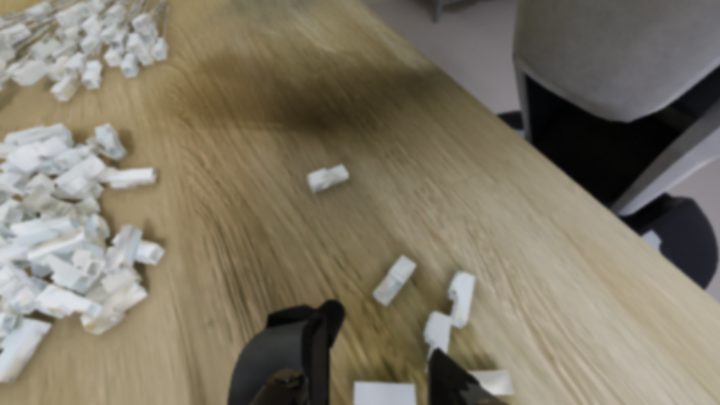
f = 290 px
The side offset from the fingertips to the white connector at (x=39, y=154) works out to 20.2 centimeters to the left.
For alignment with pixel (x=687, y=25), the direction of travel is right.
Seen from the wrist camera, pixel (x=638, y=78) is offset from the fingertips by 19.3 centimeters to the right.
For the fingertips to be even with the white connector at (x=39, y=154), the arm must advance 5.4 centimeters.
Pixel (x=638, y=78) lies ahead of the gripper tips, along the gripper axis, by 8.2 centimeters.
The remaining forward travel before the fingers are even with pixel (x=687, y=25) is 4.6 centimeters.
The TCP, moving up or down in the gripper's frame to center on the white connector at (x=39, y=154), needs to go 10.2 centimeters up.
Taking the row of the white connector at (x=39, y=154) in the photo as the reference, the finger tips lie below it.
